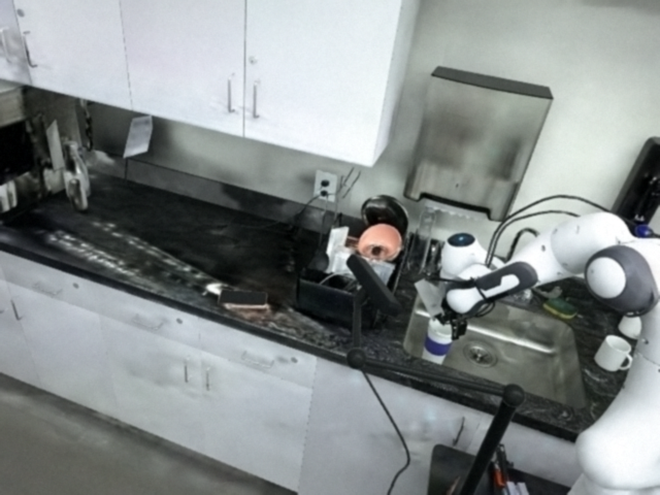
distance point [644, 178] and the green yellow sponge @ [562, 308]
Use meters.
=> 0.50
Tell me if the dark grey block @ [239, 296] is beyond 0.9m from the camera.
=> yes
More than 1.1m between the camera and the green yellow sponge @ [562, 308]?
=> yes
